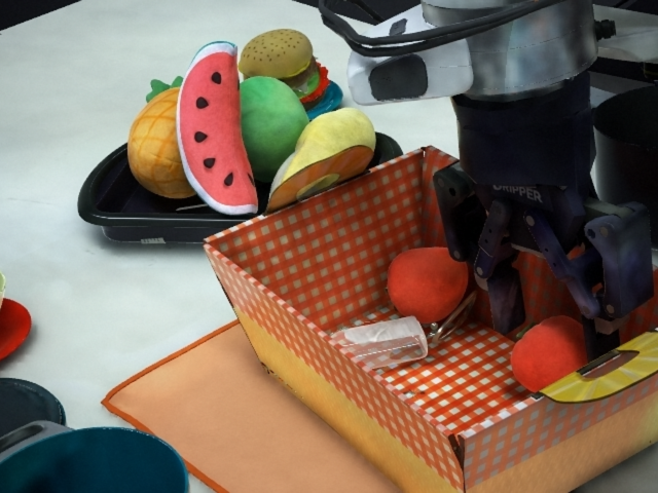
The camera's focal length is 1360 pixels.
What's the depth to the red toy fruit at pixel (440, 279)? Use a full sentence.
The camera depth at the red toy fruit at pixel (440, 279) is 86.3 centimeters.

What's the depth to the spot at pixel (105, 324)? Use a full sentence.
The camera depth at the spot at pixel (105, 324) is 96.0 centimeters.

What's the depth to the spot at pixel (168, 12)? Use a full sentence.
The camera depth at the spot at pixel (168, 12) is 148.5 centimeters.

